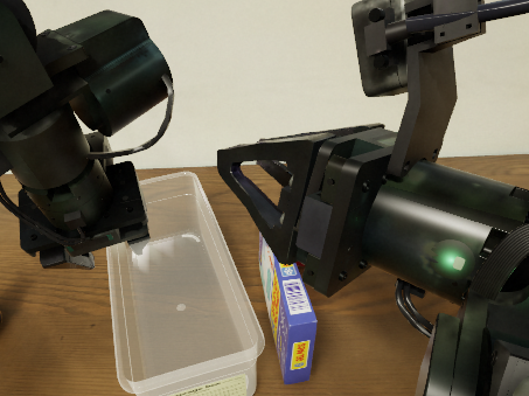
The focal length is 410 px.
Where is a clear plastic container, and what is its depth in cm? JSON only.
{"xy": [217, 340], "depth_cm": 48.5}
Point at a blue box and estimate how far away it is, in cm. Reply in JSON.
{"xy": [294, 332], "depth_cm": 37.7}
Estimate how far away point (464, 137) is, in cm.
71.6
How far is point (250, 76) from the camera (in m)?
0.673
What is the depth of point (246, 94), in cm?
69.3
